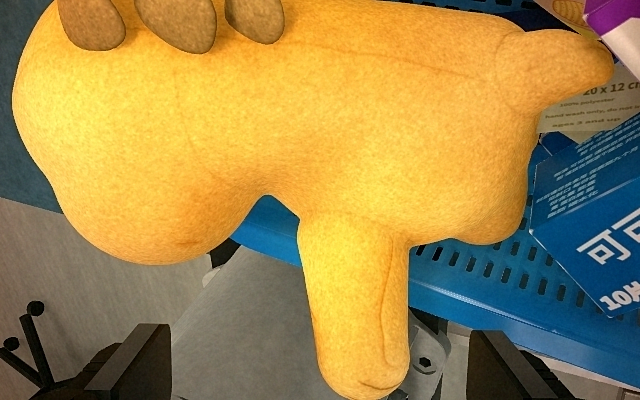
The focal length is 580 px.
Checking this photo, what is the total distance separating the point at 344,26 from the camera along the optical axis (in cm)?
18.8

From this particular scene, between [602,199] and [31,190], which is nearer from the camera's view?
[602,199]

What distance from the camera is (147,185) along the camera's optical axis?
7.47 inches

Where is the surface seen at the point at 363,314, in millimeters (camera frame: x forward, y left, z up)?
(197, -15, -39)

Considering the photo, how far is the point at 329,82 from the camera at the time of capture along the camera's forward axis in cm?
18.2

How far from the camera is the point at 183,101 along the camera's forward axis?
0.18 meters

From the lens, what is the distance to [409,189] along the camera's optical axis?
198 mm

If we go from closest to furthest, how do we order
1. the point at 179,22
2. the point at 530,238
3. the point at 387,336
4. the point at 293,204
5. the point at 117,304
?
the point at 179,22, the point at 387,336, the point at 293,204, the point at 530,238, the point at 117,304

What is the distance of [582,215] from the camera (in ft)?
0.67

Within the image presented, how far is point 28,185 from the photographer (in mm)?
533

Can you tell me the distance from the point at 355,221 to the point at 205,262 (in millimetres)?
1479

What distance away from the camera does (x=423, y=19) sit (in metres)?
0.20

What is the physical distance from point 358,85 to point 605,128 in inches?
4.17

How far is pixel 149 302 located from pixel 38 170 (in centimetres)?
141.2

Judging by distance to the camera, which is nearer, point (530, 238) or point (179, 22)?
point (179, 22)

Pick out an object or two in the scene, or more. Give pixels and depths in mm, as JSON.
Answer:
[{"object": "plush dinosaur", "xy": [177, 119], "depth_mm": 181}]

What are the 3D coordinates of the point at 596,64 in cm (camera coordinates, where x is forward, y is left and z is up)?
(18.2, -8.6, 4.2)

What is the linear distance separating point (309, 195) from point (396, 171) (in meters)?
0.04
